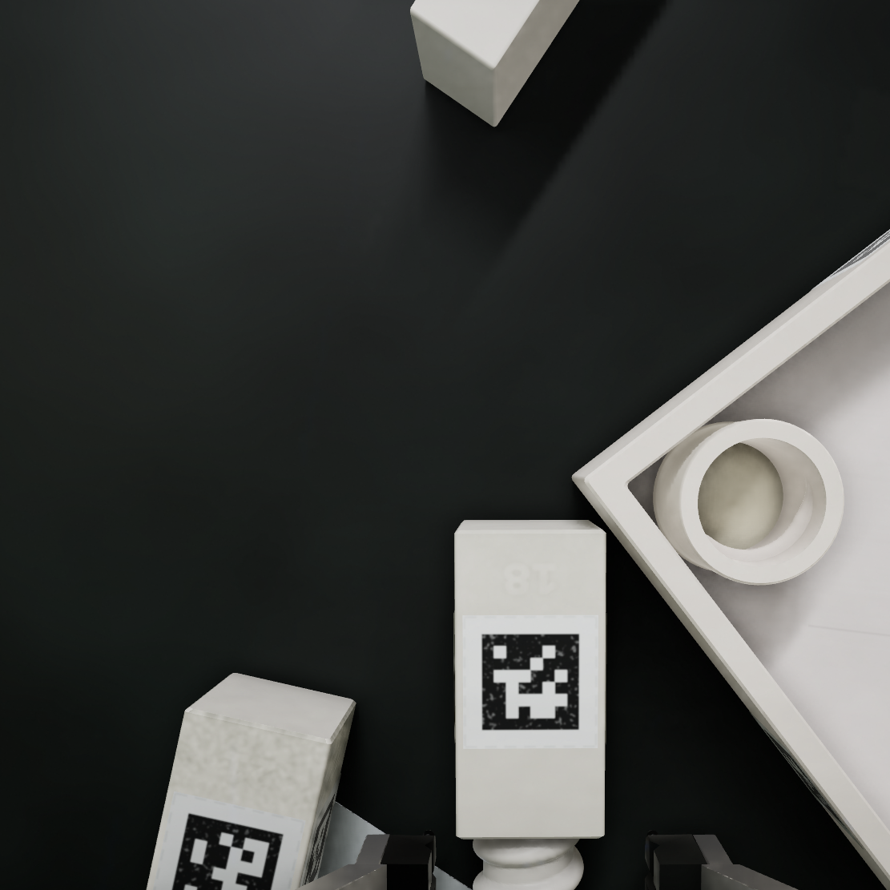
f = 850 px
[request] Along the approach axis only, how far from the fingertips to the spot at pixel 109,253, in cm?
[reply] I'd say 1.3 centimeters.
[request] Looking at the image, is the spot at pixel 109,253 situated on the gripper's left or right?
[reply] Left, no doubt.
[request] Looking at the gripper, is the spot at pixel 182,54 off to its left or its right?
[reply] Left!
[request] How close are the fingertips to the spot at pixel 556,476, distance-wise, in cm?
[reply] 8.6 centimeters in a straight line.
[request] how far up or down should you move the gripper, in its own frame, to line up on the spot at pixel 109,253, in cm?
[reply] You'd move 13.5 centimeters up.
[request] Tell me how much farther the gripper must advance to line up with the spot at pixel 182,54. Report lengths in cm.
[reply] I'd say 1.2 centimeters.
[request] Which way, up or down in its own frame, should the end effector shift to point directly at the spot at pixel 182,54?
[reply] Go up.
